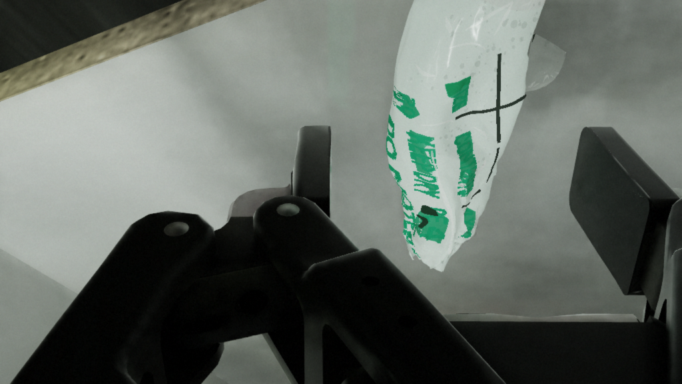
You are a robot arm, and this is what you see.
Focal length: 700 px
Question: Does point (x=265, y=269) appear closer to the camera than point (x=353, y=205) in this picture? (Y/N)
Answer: Y.

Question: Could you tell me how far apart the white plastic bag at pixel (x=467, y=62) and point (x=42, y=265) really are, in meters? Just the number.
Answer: 0.195

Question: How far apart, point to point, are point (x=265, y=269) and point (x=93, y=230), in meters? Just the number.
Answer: 0.159

